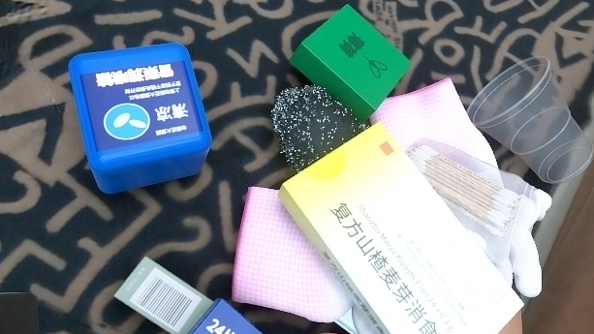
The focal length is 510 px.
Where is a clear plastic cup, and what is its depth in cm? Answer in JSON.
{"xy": [554, 142], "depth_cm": 32.3}
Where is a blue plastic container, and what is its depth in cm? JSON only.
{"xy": [118, 122], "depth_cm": 22.0}
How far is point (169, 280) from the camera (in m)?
0.237
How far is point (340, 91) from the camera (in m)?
0.296
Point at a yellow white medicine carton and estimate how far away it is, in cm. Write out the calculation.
Position in the image: (392, 271)
Edge pixels: (350, 297), (457, 219)
Size in pixels = √((457 - 350)² + (297 - 219)²) = 132 px
True size ≈ 6.7 cm
Depth = focal length · true size / size in pixels = 510 · 6.7 / 132 = 25.9 cm
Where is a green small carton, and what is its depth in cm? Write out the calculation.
Position in the image: (354, 50)
Edge pixels: (315, 30), (387, 95)
Size in pixels = √((387 - 315)² + (95 - 30)²) = 97 px
True size ≈ 5.8 cm
Depth = focal length · true size / size in pixels = 510 · 5.8 / 97 = 30.5 cm
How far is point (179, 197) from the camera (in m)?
0.274
